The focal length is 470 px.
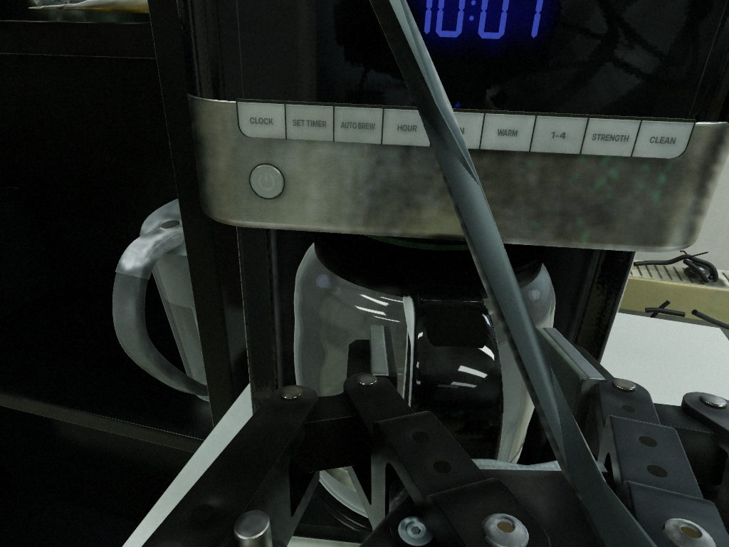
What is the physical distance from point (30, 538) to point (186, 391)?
0.985 m

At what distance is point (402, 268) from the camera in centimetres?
20.4

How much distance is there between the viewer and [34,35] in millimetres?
387

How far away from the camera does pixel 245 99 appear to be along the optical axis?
0.515ft

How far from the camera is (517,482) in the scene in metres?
0.089

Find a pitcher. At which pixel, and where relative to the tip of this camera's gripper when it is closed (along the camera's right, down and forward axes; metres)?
(124, 310), offset (-0.256, 0.008, 0.271)

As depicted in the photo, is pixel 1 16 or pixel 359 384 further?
pixel 1 16

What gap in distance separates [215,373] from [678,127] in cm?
40.7

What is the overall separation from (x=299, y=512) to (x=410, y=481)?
1.62 inches

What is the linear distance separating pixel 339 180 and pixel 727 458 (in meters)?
0.133

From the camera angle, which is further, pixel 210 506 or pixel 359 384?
pixel 359 384

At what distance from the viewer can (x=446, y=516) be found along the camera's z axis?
0.070 metres

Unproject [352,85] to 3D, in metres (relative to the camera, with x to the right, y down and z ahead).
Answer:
(-0.004, -0.061, 0.153)

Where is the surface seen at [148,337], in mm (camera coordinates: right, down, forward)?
(-208, 62, 456)

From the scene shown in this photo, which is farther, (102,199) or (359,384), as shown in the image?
(102,199)

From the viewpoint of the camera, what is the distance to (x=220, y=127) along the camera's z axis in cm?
16.4

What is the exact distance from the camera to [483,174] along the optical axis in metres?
0.162

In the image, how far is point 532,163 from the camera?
159mm
